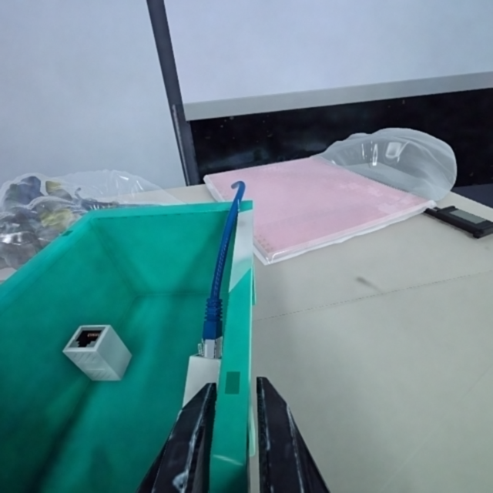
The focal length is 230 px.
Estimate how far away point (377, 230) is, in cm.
34.7
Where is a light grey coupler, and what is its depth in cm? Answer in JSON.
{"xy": [98, 351], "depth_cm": 12.7}
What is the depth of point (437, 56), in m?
0.646
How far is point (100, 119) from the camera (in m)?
0.615
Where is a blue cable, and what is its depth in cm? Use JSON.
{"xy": [212, 348], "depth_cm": 11.8}
